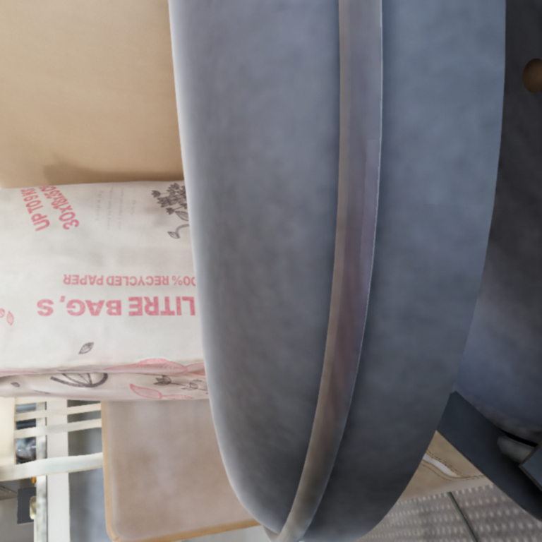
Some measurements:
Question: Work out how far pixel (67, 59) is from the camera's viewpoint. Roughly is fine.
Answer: 67 centimeters

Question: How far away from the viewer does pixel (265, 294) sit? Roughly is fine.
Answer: 8 centimeters

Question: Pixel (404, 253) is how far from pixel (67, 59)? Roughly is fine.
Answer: 70 centimeters

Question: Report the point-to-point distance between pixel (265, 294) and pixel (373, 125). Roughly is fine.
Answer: 3 centimeters

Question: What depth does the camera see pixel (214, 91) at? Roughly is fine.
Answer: 8 centimeters

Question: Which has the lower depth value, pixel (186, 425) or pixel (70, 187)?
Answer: pixel (70, 187)

